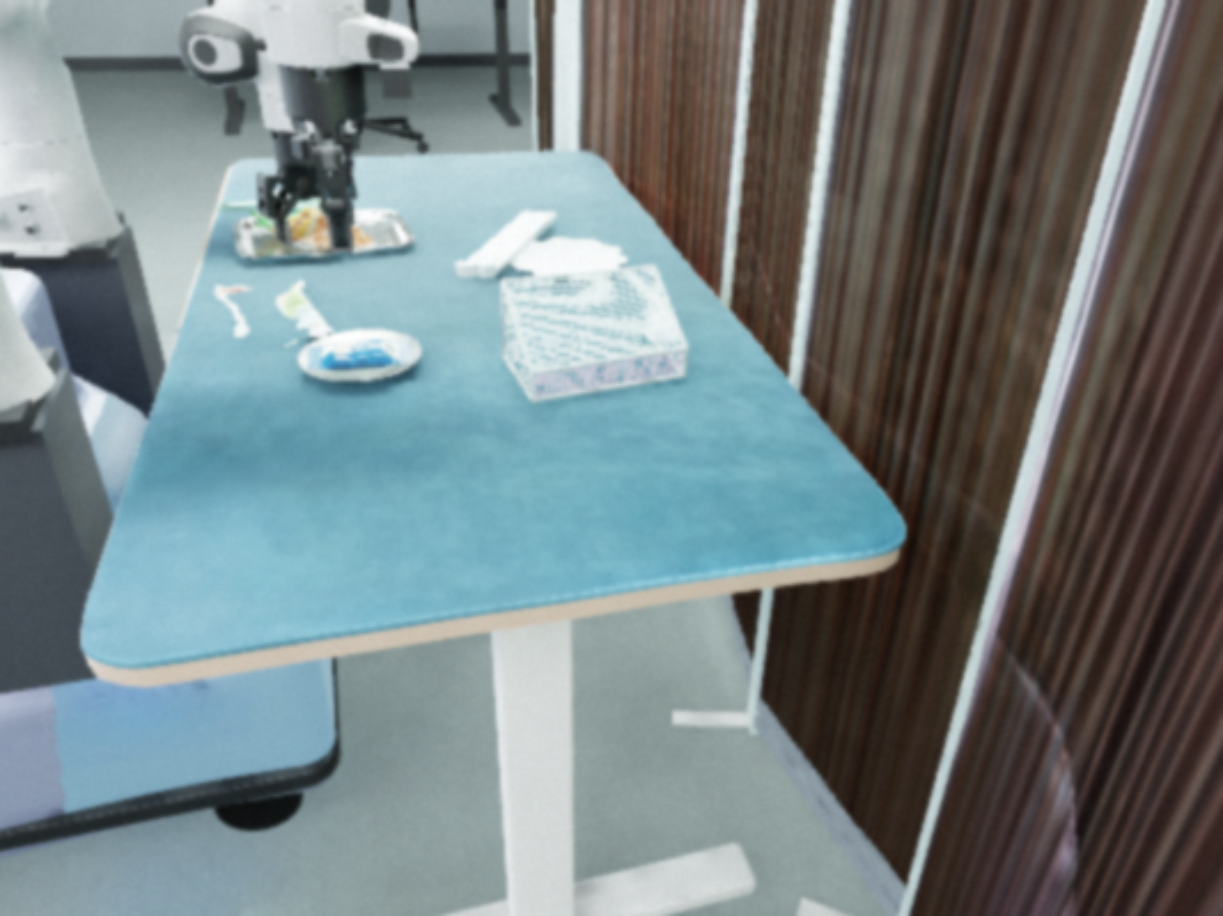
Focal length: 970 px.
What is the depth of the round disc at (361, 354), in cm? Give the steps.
Actual size ≈ 13.6 cm
Endpoints: (298, 354), (419, 354)
Apparent size = 419 - 298 = 121 px
Distance = focal length × actual size / apparent size = 970 × 13.6 / 121 = 109.0 cm
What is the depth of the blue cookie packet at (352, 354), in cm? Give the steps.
Actual size ≈ 11.5 cm
Endpoints: (307, 354), (410, 354)
Apparent size = 410 - 307 = 103 px
Distance = focal length × actual size / apparent size = 970 × 11.5 / 103 = 108.3 cm
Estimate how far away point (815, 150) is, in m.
1.190
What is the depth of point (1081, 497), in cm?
84.6
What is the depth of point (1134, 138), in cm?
75.1
